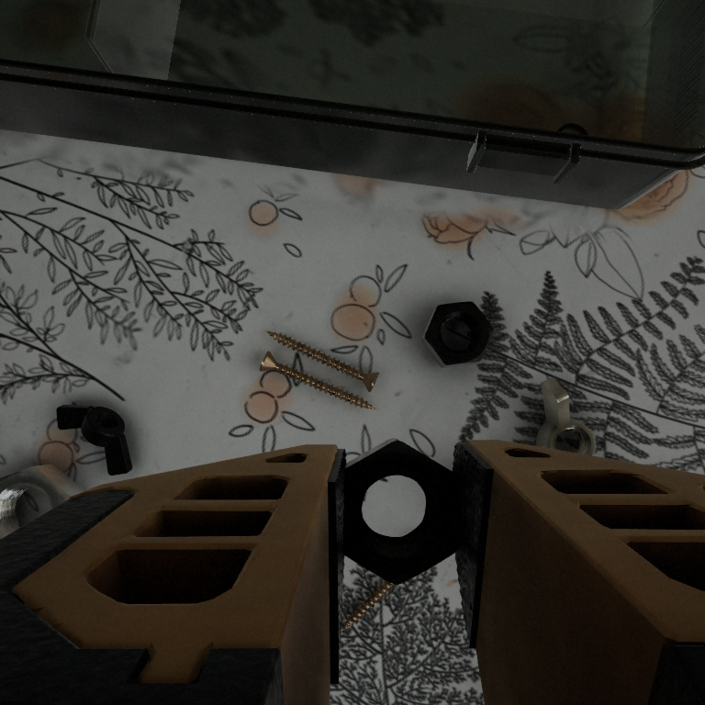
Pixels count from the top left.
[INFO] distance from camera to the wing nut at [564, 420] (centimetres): 19
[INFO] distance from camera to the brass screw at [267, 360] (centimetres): 20
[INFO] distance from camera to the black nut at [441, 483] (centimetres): 9
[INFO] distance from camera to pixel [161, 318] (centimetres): 20
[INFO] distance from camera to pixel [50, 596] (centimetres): 4
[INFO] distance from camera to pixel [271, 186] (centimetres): 21
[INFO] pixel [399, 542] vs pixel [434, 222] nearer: pixel [399, 542]
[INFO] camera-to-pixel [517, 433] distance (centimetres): 20
